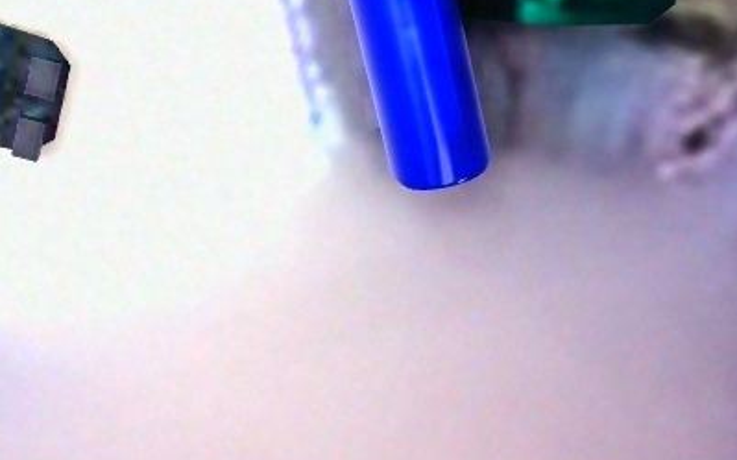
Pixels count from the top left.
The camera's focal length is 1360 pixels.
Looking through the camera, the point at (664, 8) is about 9.3 inches away.
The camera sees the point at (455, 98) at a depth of 9.3 inches.
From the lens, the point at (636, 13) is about 9.4 inches away.
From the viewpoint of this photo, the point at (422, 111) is 9.3 inches away.
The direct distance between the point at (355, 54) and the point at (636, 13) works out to 2.1 inches.
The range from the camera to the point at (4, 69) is 10.0 inches.
